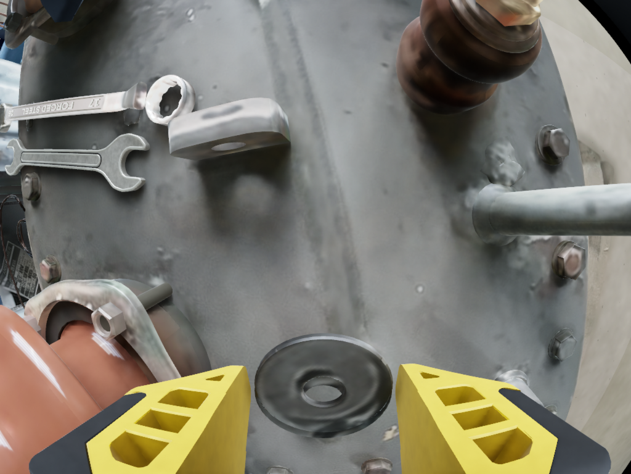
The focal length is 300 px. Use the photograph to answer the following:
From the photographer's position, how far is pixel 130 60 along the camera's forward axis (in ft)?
0.478

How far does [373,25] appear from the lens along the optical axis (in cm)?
13.2

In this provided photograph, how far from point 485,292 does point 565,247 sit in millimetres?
58

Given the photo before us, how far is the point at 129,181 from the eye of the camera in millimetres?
151

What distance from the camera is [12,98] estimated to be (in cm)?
30.7

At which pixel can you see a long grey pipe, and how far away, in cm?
(566, 217), 9.9 cm

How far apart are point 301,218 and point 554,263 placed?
14.7cm

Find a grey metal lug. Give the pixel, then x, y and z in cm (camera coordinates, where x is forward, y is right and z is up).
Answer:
[222,126], at (11.2, -3.7, 4.4)

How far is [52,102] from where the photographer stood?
0.480ft

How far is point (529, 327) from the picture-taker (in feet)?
0.482

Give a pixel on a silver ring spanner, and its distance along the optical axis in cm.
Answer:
(78, 105), 14.6 cm

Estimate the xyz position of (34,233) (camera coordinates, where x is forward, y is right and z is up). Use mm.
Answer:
(172, -227, 3)

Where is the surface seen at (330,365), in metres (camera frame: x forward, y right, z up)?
(0.083, 0.004, -0.037)

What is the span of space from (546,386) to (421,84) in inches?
8.22

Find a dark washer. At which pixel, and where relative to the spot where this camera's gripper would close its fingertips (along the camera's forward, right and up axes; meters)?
(362, 384), offset (-0.005, 0.012, -0.001)

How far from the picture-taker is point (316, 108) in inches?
5.58

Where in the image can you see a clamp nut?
[110, 313]

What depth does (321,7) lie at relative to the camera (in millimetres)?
132

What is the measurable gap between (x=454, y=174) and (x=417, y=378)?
0.105m

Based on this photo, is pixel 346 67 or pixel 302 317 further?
pixel 302 317

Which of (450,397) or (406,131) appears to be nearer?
(450,397)

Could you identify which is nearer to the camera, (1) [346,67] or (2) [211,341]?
(1) [346,67]

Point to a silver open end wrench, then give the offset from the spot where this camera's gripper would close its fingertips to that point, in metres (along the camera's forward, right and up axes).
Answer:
[123, 182], offset (0.062, -0.115, 0.076)
